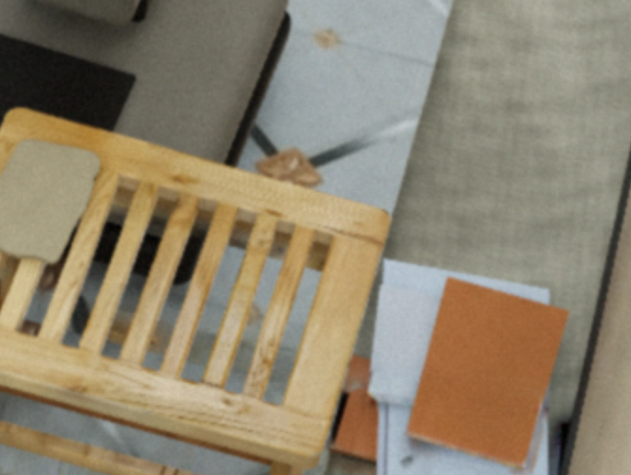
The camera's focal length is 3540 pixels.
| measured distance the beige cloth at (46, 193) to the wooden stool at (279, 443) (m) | 0.42 |
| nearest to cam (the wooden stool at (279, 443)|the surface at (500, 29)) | wooden stool at (279, 443) |
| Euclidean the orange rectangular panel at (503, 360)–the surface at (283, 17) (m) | 0.58 |
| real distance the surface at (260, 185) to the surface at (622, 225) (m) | 0.59 |
